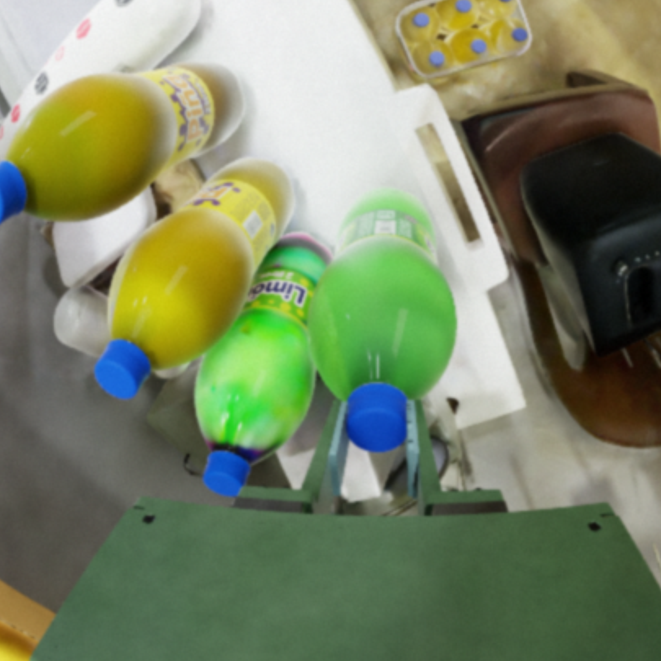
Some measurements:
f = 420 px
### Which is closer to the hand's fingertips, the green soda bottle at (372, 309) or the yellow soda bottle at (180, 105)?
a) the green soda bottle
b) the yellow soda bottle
a)

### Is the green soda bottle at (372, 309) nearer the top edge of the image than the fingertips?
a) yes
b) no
a)

